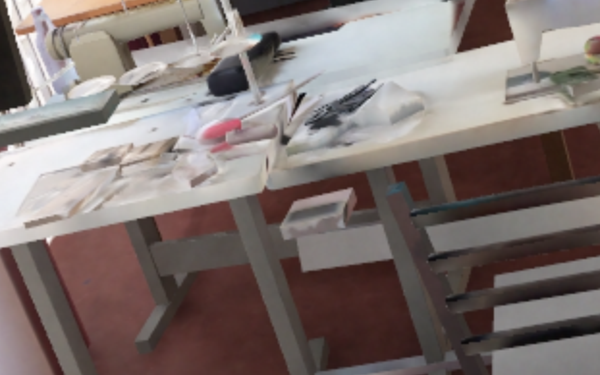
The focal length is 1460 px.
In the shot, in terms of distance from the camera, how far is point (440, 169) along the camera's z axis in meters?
3.871

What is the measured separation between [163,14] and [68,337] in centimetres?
87.3

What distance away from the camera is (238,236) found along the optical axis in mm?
4103

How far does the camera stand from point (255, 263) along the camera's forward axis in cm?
345.5

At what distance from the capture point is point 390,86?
3.274 metres

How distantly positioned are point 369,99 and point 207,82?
1.740 ft

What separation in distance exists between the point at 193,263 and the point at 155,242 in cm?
13.1

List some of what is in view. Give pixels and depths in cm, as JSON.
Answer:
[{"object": "crumpled whitish material", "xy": [334, 124], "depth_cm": 325.4}]

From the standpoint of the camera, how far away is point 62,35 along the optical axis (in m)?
3.887

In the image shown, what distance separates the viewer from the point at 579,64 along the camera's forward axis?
316.8 centimetres

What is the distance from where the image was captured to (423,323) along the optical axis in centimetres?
347.7

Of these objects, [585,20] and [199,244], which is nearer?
[585,20]

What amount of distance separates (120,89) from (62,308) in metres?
0.634

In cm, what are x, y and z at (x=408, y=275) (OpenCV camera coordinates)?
(25.2, 20.5, 342.4)

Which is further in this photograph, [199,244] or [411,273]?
[199,244]

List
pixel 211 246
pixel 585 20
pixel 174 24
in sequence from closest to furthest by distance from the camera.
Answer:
pixel 585 20 → pixel 174 24 → pixel 211 246

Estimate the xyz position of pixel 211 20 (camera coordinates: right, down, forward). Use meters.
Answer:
(-0.231, -0.435, 3.798)

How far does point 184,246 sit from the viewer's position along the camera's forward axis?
4164mm
